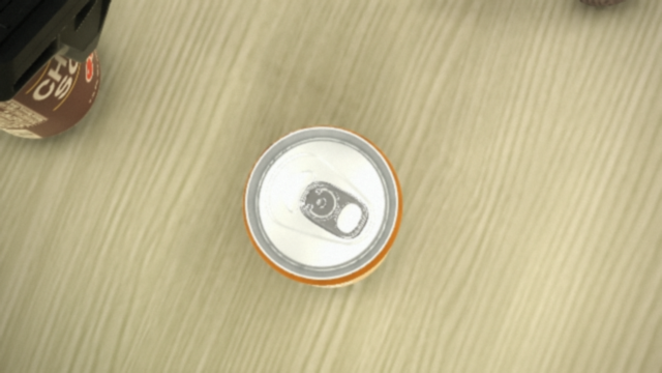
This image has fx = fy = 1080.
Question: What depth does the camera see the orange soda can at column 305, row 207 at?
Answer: approx. 0.38 m

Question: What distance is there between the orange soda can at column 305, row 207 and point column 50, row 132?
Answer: approx. 0.15 m

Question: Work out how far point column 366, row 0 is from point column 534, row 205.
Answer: approx. 0.12 m

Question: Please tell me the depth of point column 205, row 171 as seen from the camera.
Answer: approx. 0.49 m

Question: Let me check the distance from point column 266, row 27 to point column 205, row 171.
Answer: approx. 0.07 m

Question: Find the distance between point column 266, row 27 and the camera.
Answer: approx. 0.49 m

